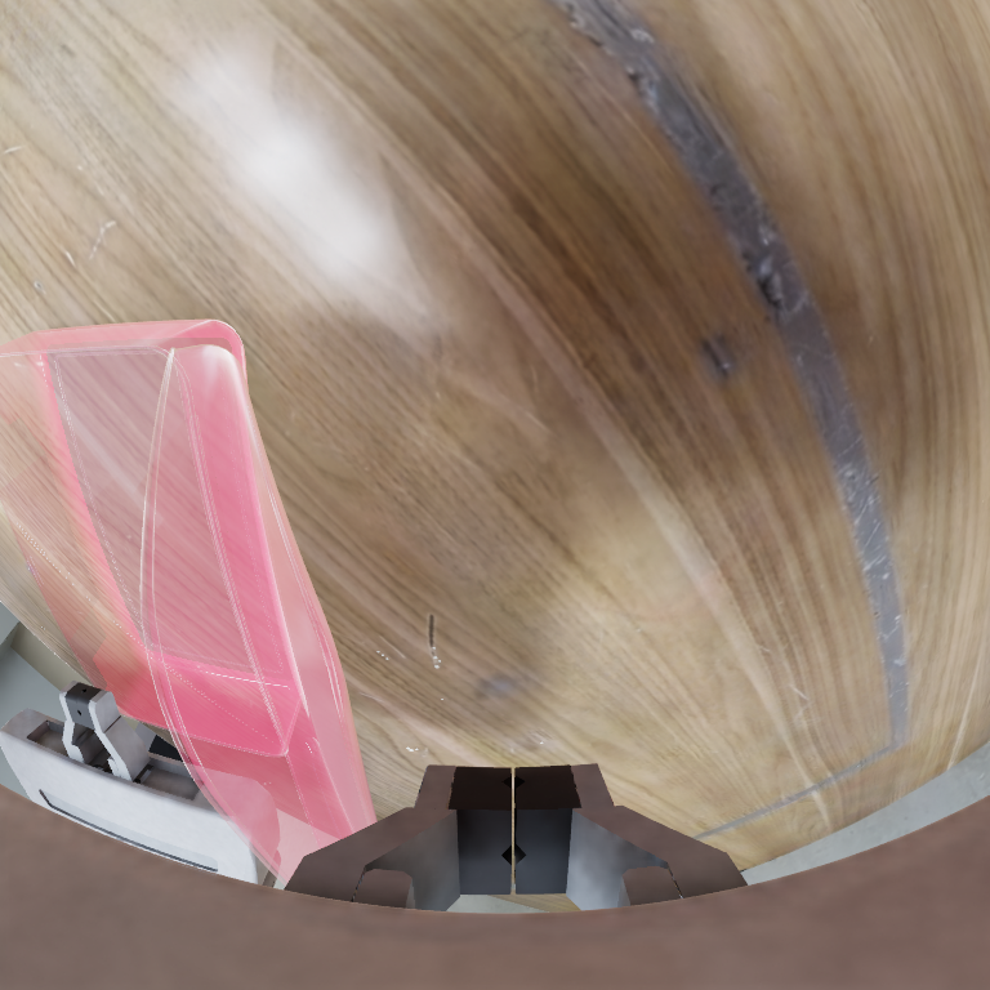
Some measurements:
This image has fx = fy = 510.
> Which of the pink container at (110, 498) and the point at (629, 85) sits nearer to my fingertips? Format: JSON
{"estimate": "point at (629, 85)"}
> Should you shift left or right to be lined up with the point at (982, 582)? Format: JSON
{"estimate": "right"}
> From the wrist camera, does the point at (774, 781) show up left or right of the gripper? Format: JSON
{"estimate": "right"}
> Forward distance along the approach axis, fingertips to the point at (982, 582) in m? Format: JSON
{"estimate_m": 0.140}
